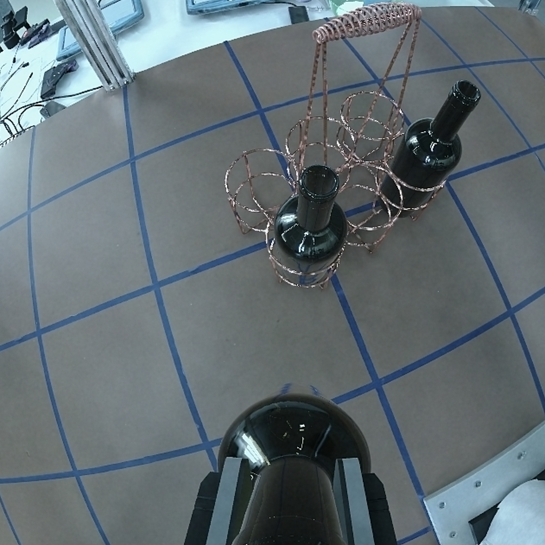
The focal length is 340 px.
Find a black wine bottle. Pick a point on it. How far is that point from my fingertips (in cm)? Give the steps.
Where the fingertips would meet: pixel (291, 489), depth: about 9.1 cm
Black wine bottle: pixel (320, 240), depth: about 29.9 cm
Forward = object depth - fingertip depth = 29.9 - 9.1 = 20.8 cm
Right of the fingertips: about 2.1 cm
Down from the fingertips: about -8.6 cm
Distance = sqrt(forward^2 + right^2 + down^2) = sqrt(20.8^2 + 2.1^2 + (-8.6)^2) = 22.6 cm
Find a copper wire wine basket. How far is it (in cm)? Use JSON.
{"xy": [323, 36], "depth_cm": 19.3}
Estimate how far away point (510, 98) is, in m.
0.591
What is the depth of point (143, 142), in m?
0.551
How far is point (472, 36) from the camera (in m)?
0.658
